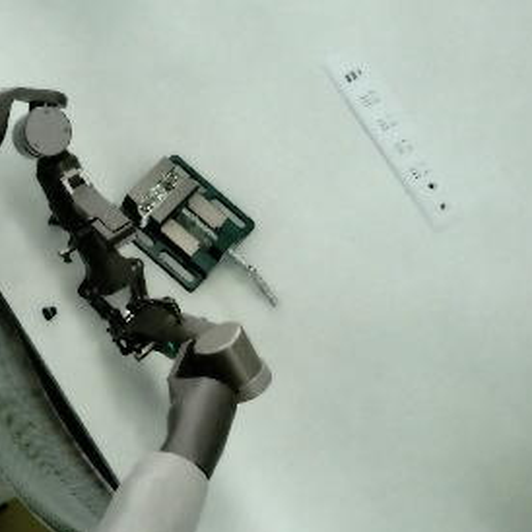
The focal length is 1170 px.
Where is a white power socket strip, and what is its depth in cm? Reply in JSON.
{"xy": [381, 111], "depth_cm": 167.3}
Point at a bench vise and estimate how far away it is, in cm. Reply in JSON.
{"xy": [187, 249], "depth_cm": 155.9}
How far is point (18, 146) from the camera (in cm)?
145.9
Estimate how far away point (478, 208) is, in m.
1.659
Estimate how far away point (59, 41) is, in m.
1.636
